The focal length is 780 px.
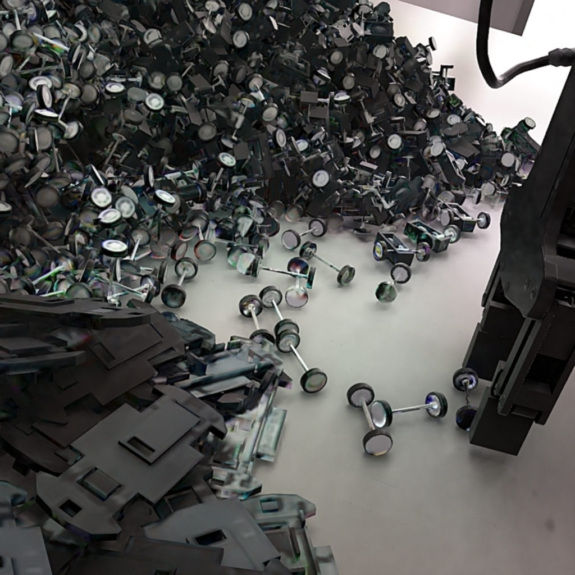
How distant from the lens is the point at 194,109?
16.88 inches

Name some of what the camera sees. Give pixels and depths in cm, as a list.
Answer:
- dark box (448,216): 45.6 cm
- loose silver axle (375,440): 26.8 cm
- toy wheel axle (461,378): 31.7 cm

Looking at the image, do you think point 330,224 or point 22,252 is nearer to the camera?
point 22,252

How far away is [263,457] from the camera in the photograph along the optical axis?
0.832ft

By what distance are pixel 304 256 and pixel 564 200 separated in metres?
0.166

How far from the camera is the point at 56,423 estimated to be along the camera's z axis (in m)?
0.227

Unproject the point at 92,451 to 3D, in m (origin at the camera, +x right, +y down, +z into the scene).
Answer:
(-0.054, 0.046, 0.217)

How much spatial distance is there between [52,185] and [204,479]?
6.32 inches

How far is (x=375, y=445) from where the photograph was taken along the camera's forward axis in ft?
0.881

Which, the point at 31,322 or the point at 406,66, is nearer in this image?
the point at 31,322

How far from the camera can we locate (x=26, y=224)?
32.0 cm

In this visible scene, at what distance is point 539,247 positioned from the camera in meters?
0.243

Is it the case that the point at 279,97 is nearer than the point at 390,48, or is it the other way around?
the point at 279,97

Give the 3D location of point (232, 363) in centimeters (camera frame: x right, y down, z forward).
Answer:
(-2.0, 2.8, 28.7)

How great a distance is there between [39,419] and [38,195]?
134 mm

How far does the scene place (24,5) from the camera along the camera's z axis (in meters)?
0.347

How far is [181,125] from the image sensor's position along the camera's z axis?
42.0cm

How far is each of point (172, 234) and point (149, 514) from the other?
17.1 cm
